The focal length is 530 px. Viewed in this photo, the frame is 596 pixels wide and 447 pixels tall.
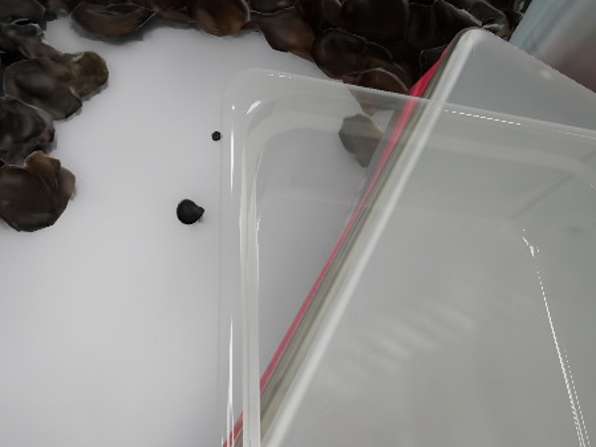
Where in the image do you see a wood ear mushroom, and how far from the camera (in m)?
(25, 192), 0.239 m

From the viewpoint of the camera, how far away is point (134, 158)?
27.8 cm

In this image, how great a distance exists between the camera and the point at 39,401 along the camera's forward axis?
21.8 cm

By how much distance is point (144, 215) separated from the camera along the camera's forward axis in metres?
0.266

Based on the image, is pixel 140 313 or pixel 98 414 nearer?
pixel 98 414

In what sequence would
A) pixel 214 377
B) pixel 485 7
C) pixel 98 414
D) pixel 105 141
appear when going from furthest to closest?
pixel 485 7 → pixel 105 141 → pixel 214 377 → pixel 98 414

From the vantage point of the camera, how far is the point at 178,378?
24.0 cm

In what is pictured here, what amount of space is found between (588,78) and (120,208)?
0.824 feet

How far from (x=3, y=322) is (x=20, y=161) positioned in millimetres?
84

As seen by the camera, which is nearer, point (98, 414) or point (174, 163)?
point (98, 414)

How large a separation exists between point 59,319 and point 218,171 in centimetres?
11.3

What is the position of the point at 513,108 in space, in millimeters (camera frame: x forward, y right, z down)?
(222, 86, -47)

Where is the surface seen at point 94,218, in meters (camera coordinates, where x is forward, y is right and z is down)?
(0.258, -0.103, -0.003)

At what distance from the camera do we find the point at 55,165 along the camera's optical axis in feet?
0.787

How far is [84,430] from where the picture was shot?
0.718 feet

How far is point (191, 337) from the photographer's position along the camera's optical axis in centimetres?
24.9

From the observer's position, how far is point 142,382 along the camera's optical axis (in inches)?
9.21

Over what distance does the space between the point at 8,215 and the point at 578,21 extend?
0.949ft
